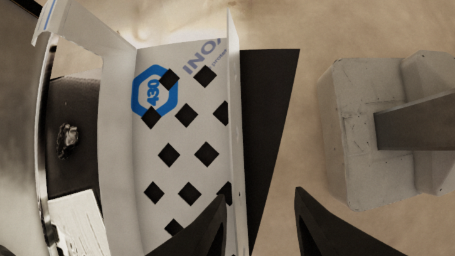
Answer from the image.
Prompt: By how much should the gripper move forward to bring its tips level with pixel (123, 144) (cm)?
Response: 3.8

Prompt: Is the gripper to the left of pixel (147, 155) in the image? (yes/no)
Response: No

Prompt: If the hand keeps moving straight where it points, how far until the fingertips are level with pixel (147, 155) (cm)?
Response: 4.4

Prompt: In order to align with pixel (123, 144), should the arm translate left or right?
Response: left

